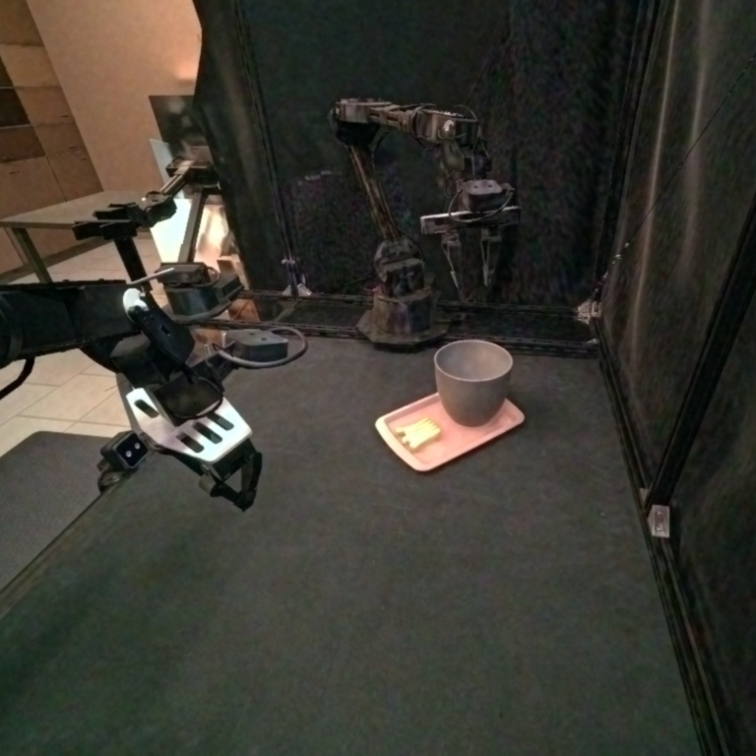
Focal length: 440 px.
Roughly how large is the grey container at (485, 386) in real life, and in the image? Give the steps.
Physical size ≈ 14.7 cm
Opposite edges: (473, 339), (473, 426)
Apparent size = 426 - 339 = 87 px
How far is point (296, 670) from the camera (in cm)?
43.5
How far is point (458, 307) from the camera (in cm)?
110.1
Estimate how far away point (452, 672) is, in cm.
43.3
